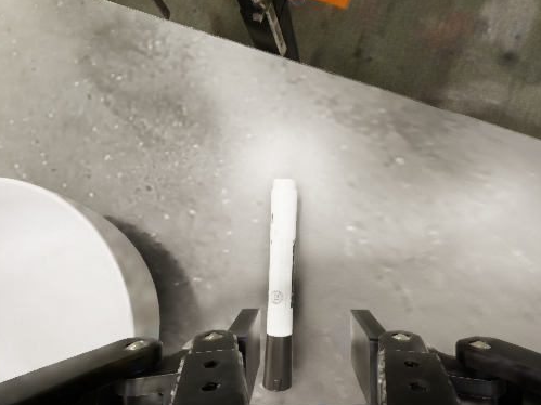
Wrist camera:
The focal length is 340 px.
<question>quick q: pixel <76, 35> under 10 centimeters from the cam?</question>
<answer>No</answer>
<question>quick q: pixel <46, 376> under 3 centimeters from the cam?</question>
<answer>No</answer>
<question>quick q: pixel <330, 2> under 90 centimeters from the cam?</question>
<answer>No</answer>
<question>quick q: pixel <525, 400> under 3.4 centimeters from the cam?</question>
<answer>No</answer>
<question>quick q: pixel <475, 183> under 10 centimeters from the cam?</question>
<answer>No</answer>
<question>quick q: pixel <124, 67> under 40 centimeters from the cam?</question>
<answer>Yes</answer>
